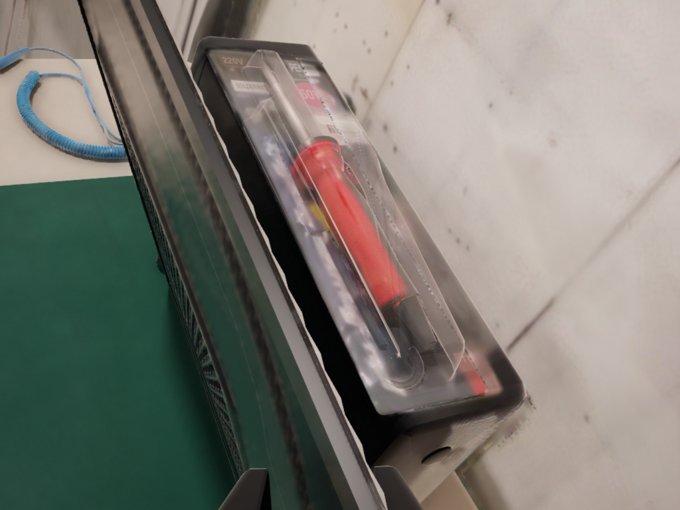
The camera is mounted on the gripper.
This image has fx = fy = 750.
closer to camera (the black vented panel at pixel [285, 425] vs the point at [58, 255]): the black vented panel at pixel [285, 425]
the point at [28, 115] depth from viewpoint: 59.5 cm
the point at [238, 63] z-depth: 49.8 cm
estimated depth of the point at [58, 339]: 48.2 cm
